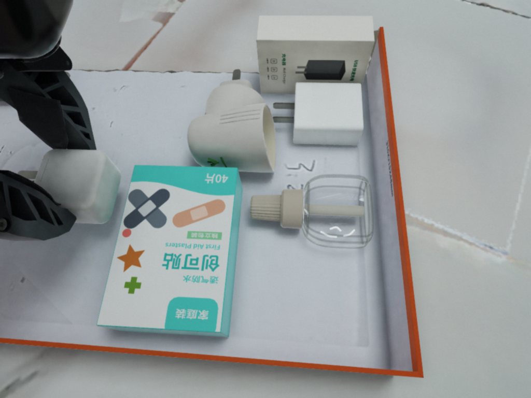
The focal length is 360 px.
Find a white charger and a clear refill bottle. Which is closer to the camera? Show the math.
White charger: pixel (320, 116), depth: about 25.1 cm
Clear refill bottle: pixel (338, 195), depth: about 22.1 cm
Comparison: 22.1 < 25.1
Answer: clear refill bottle
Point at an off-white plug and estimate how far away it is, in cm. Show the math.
Location: (238, 133)
Endpoints: (191, 120), (273, 120)
Apparent size = 273 - 191 = 82 px
True size: about 5.5 cm
Depth = focal length * true size / apparent size = 360 * 5.5 / 82 = 24.1 cm
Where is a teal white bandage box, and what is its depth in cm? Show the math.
Location: (175, 285)
Endpoints: (162, 333), (178, 166)
Apparent size = sqrt((178 - 162)^2 + (333 - 166)^2) = 168 px
True size: about 9.9 cm
Depth = focal length * true size / apparent size = 360 * 9.9 / 168 = 21.2 cm
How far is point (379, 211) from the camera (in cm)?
24.0
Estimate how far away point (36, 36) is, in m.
0.10
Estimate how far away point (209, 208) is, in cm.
21.7
